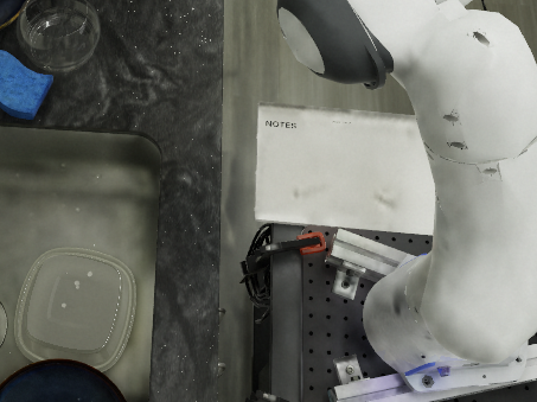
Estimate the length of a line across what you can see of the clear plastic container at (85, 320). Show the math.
Real size ≈ 17.4 cm
Edges: (17, 299), (133, 316)
Apparent size = √((133 - 17)² + (316 - 299)²) = 117 px
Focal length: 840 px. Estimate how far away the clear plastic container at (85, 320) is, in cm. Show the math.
Distance from the camera = focal length × real size / apparent size = 840 × 17.4 / 117 = 124.9 cm
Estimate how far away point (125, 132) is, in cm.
122.6
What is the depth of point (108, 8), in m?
1.31
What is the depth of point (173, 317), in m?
1.11
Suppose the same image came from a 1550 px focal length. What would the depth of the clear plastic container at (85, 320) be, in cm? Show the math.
Distance from the camera = focal length × real size / apparent size = 1550 × 17.4 / 117 = 230.5 cm
